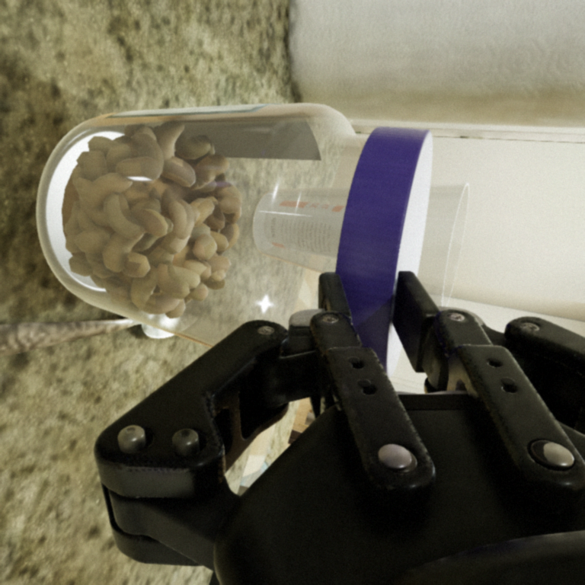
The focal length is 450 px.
Input: the depth at the silver utensil at (28, 334), in cm? Format: JSON
Output: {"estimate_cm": 23.6}
Input: What's the range from the camera to the surface at (361, 84), in cm? Format: JSON
Output: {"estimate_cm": 42.2}
Input: Measured from the camera, is the surface at (317, 68) farther than the surface at (422, 555)? Format: JSON
Output: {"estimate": true}
Input: Farther one, the surface at (384, 257) or the surface at (234, 538)? Format: JSON
Output: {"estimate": "surface at (384, 257)"}
Input: Please tell me whether the surface at (131, 497) or the surface at (27, 430) is farther from the camera. Format: JSON
Output: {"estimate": "surface at (27, 430)"}
Input: What's the length of the vector from the surface at (131, 497) to the silver utensil at (28, 334), in cm? Format: JSON
Output: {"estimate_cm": 19.0}
